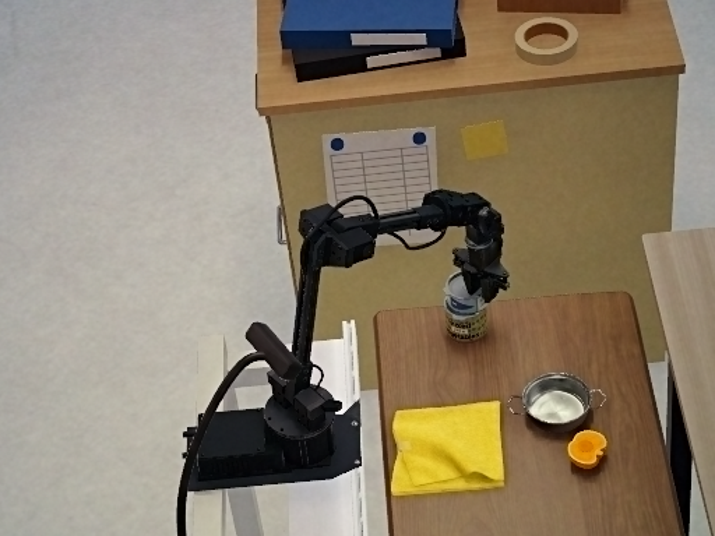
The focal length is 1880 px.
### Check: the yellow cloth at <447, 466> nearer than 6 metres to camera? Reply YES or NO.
YES

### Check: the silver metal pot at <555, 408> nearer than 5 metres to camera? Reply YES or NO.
YES

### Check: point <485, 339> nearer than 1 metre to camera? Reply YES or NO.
NO

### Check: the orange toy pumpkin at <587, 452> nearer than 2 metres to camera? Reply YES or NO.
NO

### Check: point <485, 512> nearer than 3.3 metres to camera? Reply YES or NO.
YES

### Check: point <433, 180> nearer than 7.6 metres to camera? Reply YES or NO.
YES

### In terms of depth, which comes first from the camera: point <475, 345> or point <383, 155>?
Point <475, 345>

